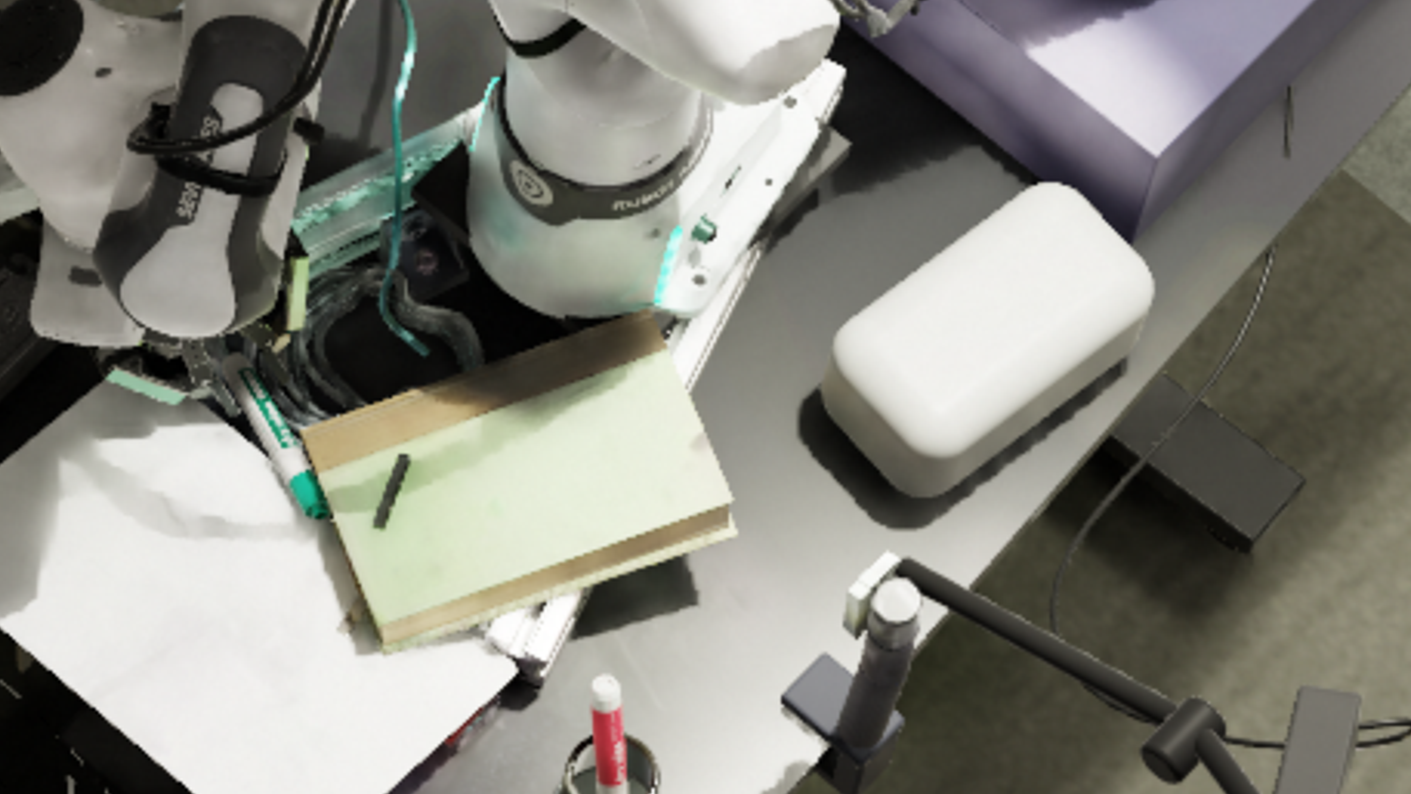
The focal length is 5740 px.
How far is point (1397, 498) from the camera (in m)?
4.463
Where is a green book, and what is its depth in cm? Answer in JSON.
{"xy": [625, 427], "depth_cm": 330.2}
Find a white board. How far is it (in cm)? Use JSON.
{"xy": [211, 557], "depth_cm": 329.5}
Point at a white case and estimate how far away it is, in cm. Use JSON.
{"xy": [1014, 279], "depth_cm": 334.6}
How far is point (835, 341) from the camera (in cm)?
334.3
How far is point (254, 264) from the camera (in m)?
3.011
